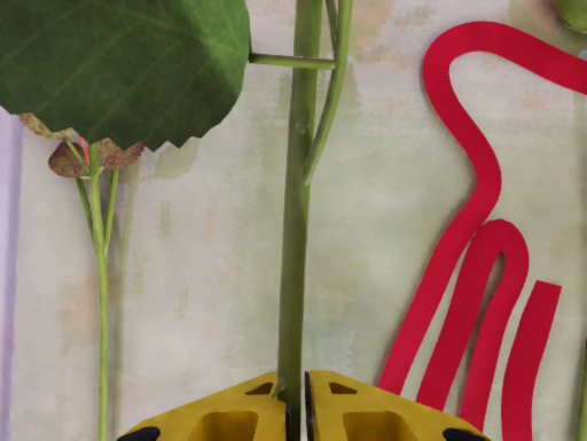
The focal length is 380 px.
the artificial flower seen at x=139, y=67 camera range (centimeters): 4
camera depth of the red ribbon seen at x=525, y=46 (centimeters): 16
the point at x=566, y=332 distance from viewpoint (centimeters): 17
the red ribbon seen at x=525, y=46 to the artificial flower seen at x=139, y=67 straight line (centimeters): 17
